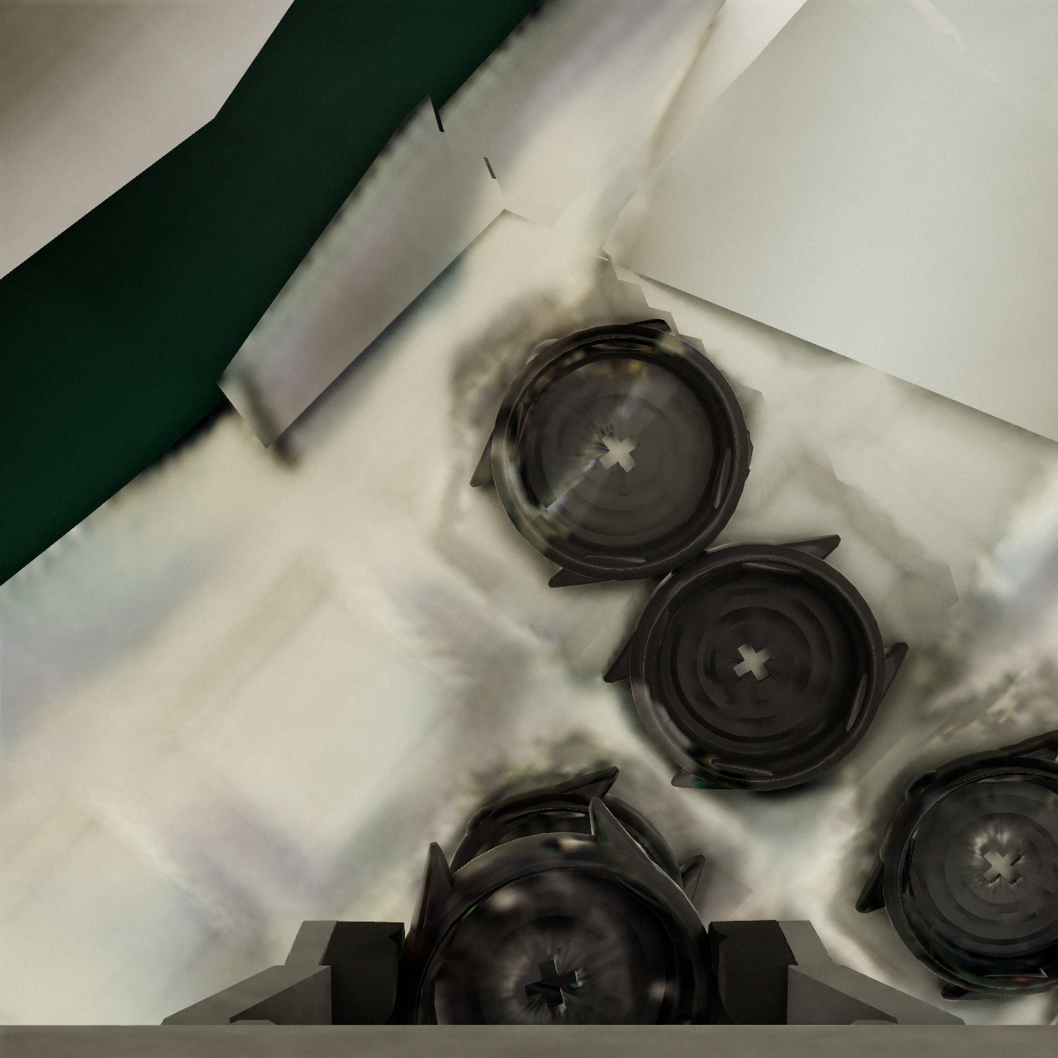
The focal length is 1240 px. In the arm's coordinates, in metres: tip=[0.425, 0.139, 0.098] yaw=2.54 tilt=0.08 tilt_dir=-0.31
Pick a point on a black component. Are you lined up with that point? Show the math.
Black component: pixel (682, 425)
Spot straight below the gripper: (571, 826)
Error right in the picture: about 0.019 m
Error up in the picture: about 0.078 m
Picture right, in the arm's axes = (cos(yaw), sin(yaw)) = (cos(2.54), sin(2.54)) = (-0.824, 0.566)
Picture up, in the arm's axes = (-sin(yaw), cos(yaw)) = (-0.566, -0.824)
Move = error right * picture right + error up * picture up = 0.019 * (-0.824, 0.566) + 0.078 * (-0.566, -0.824) = (-0.060, -0.054) m
New position = tip + move = (0.425, 0.139) + (-0.060, -0.054) = (0.365, 0.085) m
Length of the move = sqrt((-0.060)^2 + (-0.054)^2) = 0.081 m
Lined up (within 0.02 m)? 0.081 >= 0.02, so no
